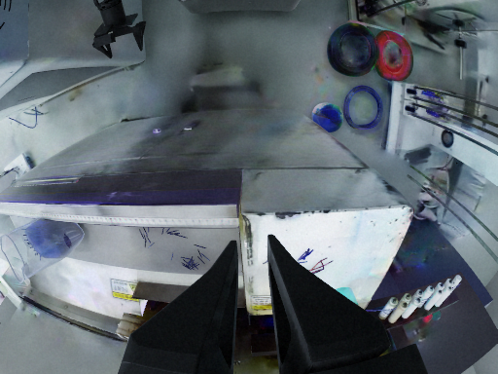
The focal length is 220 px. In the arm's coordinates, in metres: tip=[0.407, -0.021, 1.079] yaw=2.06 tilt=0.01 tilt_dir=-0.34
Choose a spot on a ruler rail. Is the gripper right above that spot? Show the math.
Ruler rail: pixel (158, 215)
Where the gripper would land: (250, 95)
Offset right in the picture ≈ -0.133 m
Offset up in the picture ≈ -0.086 m
Picture right, in the arm's axes = (cos(yaw), sin(yaw)) = (cos(2.06), sin(2.06)) = (-0.470, 0.883)
Picture up, in the arm's axes = (-sin(yaw), cos(yaw)) = (-0.883, -0.470)
Move = offset right × picture right + offset up × picture up = -0.133 × (-0.470, 0.883) + (-0.086) × (-0.883, -0.470) = (0.138, -0.077) m
New position = tip + move = (0.407, -0.021) + (0.138, -0.077) = (0.545, -0.098) m
Length of the move = √(0.138² + (-0.077)²) = 0.158 m
Lined up (within 0.02 m)? 0.158 ≥ 0.02, so no
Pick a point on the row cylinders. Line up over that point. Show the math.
Row cylinders: pixel (403, 309)
Where the gripper would land: (250, 95)
Offset right in the picture ≈ 0.308 m
Offset up in the picture ≈ -0.306 m
Picture right, in the arm's axes = (cos(yaw), sin(yaw)) = (cos(2.06), sin(2.06)) = (-0.470, 0.883)
Picture up, in the arm's axes = (-sin(yaw), cos(yaw)) = (-0.883, -0.470)
Move = offset right × picture right + offset up × picture up = 0.308 × (-0.470, 0.883) + (-0.306) × (-0.883, -0.470) = (0.125, 0.416) m
New position = tip + move = (0.407, -0.021) + (0.125, 0.416) = (0.532, 0.395) m
Length of the move = √(0.125² + 0.416²) = 0.434 m
Lined up before moving (within 0.02 m)? 0.434 ≥ 0.02, so no
